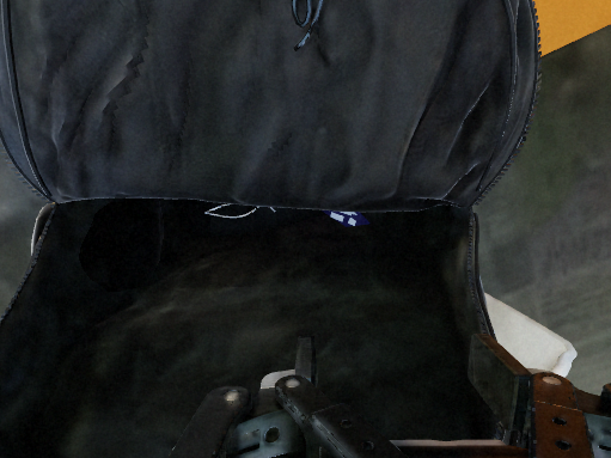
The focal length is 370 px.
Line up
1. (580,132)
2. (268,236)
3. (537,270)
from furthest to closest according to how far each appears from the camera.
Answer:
(537,270), (580,132), (268,236)

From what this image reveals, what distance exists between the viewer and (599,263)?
3.584 feet

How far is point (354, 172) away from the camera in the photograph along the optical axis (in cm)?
24.7

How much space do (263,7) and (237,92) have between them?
0.137ft

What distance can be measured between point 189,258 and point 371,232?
0.224 m

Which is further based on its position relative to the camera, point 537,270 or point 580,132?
point 537,270

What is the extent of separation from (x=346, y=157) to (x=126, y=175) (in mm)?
136

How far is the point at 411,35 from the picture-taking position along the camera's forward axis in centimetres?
21.4

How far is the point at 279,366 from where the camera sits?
0.823 ft

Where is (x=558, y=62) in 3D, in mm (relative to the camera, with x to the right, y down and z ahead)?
(597, -371, 953)

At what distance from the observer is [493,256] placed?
1064 mm

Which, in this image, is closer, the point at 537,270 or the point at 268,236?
the point at 268,236

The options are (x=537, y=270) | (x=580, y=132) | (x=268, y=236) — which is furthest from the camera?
(x=537, y=270)

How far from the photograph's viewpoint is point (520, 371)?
121 mm

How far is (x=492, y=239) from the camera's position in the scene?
1.052 meters

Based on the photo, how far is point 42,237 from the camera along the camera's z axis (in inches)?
9.11

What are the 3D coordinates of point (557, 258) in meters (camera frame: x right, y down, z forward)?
(0.729, 0.106, 1.080)

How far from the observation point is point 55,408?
20.4cm

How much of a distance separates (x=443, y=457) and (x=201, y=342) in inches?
8.62

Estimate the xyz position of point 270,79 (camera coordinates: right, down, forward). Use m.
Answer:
(-0.019, -0.077, 0.219)

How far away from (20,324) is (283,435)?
19.4 cm

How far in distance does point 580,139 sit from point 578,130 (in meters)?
0.023
